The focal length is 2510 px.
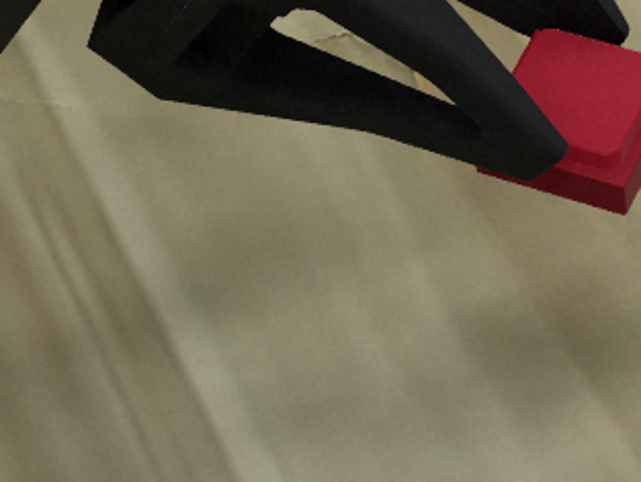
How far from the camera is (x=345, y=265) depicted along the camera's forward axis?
0.607 m

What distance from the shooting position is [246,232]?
24.30 inches

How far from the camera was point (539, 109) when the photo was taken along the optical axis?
0.469 metres

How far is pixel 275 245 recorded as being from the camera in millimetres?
614

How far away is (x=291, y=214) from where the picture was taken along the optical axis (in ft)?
2.031

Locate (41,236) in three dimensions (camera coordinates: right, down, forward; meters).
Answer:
(-0.069, -0.001, 0.624)

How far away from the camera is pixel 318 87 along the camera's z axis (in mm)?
480

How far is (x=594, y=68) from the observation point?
1.602 ft

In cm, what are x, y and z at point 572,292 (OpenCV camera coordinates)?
(6.0, 1.2, 59.4)

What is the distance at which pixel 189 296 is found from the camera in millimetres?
607

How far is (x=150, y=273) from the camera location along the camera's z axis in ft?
2.011
